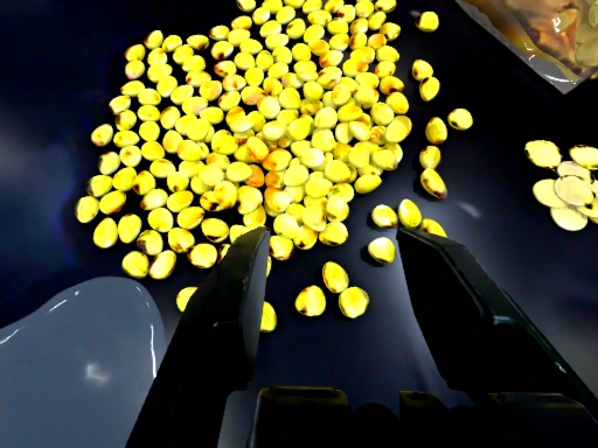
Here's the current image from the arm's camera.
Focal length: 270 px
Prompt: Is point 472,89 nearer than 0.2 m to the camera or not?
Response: no

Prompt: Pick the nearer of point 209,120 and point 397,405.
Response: point 397,405

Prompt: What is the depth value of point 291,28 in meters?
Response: approximately 0.349 m

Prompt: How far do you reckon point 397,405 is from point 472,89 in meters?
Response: approximately 0.345 m

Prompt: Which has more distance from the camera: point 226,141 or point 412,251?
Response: point 226,141

